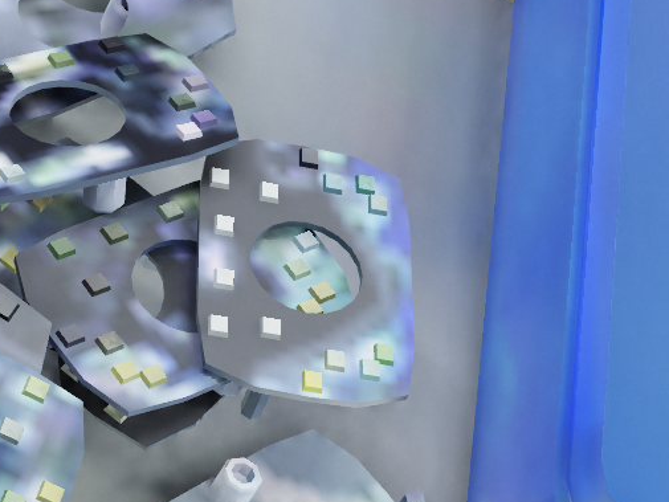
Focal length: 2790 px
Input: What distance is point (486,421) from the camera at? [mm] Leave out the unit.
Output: 582
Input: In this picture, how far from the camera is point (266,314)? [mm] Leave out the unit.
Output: 517
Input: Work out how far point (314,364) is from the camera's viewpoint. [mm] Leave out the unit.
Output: 513
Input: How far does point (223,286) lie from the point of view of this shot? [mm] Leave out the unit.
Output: 518
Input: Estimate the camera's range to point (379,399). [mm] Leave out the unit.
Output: 512
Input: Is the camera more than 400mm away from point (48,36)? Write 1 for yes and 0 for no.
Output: 1
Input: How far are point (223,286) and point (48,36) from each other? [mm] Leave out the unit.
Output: 77
